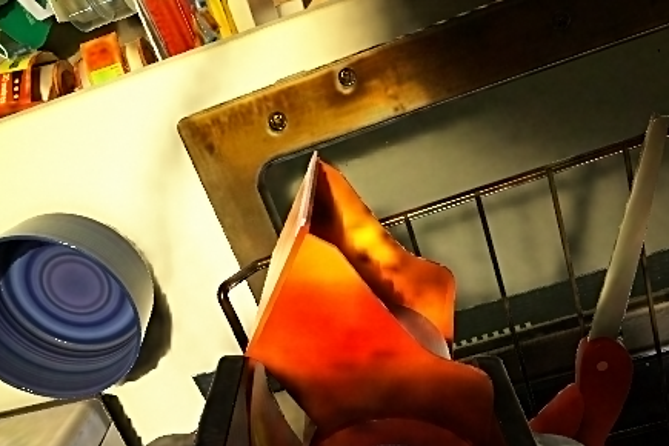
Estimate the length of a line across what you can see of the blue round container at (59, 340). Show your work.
Real size ≈ 11.2 cm
Opposite edges: (20, 388), (77, 215)
Apparent size = √((77 - 20)² + (388 - 215)²) = 182 px
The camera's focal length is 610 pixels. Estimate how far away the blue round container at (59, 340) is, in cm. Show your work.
Distance = focal length × real size / apparent size = 610 × 11.2 / 182 = 37.5 cm
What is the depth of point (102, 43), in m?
0.46
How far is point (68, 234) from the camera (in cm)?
33.4
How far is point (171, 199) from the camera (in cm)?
36.6
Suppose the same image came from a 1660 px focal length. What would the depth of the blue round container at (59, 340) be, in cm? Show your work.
Distance = focal length × real size / apparent size = 1660 × 11.2 / 182 = 102.2 cm
